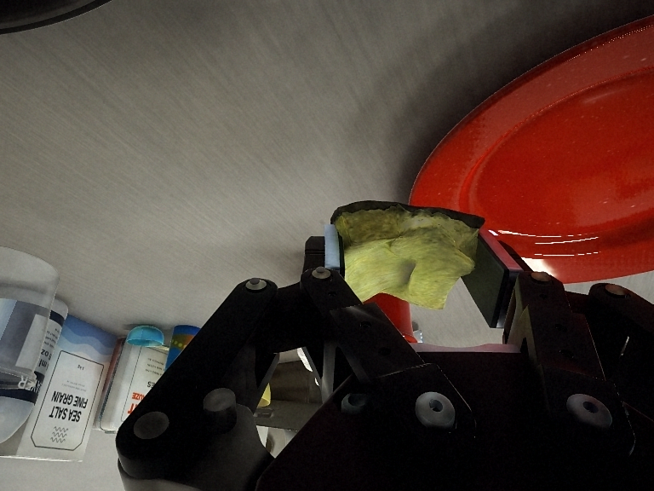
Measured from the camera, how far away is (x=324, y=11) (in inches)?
7.56

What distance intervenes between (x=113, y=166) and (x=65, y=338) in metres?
0.363

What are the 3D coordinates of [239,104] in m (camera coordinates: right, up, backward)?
(-0.050, 0.081, -0.241)

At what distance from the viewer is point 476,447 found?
7.4 centimetres

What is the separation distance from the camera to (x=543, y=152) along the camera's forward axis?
262mm

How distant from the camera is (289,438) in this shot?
88.8 cm

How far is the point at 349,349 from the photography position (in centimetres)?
8.8

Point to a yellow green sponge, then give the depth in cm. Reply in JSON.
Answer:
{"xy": [379, 239], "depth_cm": 14.1}

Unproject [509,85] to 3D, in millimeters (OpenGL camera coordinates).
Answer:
(86, 75, -199)

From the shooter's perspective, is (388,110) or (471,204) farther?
(471,204)

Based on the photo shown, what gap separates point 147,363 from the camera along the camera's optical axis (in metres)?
0.632

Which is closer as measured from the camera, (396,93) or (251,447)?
(251,447)

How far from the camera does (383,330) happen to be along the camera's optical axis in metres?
0.092

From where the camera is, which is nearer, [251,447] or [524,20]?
[251,447]

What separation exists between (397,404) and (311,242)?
0.087 m

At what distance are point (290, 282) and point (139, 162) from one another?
210 millimetres

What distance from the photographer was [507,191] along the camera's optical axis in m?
0.298

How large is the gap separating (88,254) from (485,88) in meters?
0.377
